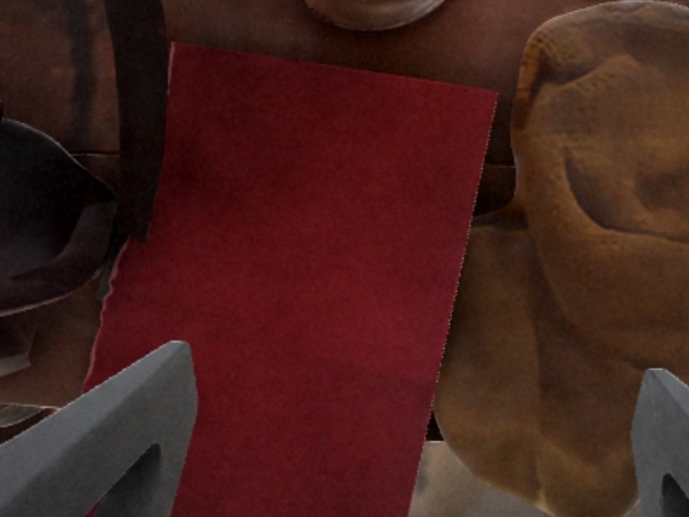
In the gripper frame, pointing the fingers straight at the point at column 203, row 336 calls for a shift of 3.6 inches left and 4.3 inches down.
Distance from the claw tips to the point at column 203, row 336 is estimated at 7.7 inches.
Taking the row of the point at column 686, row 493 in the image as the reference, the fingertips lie above it.
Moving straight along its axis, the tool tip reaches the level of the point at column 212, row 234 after 6.3 inches.
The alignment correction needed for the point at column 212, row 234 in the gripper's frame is 3.5 inches left and 3.0 inches down.
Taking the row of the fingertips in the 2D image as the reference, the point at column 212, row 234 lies above it.
